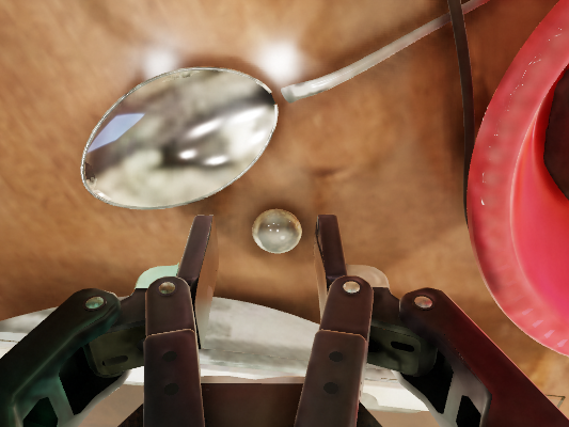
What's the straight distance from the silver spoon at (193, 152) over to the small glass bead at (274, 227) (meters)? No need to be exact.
0.04m
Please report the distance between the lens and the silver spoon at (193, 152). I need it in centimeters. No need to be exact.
19cm
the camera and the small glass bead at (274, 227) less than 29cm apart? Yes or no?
yes
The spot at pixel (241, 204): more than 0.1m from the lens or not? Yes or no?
yes
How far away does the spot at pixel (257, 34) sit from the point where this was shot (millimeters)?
175mm
